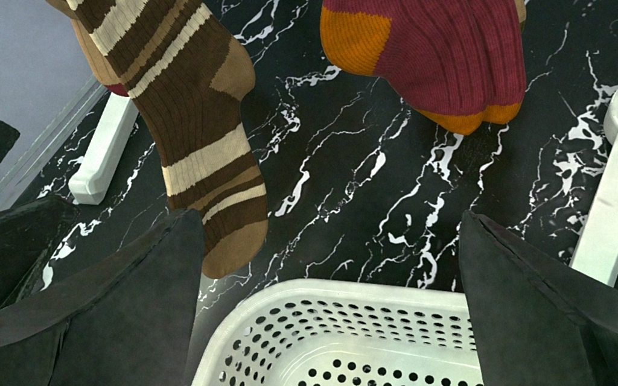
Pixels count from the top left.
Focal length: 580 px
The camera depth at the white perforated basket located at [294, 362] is 47.2 cm.
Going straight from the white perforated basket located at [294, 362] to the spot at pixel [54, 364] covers 40.6 cm.
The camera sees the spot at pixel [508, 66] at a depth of 38.3 cm.
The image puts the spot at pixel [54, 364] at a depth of 8.2 cm.
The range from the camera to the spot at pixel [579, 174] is 48.5 cm.
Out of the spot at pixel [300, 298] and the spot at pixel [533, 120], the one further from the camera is the spot at pixel [533, 120].
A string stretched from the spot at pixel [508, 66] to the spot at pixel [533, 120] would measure 15.3 cm.
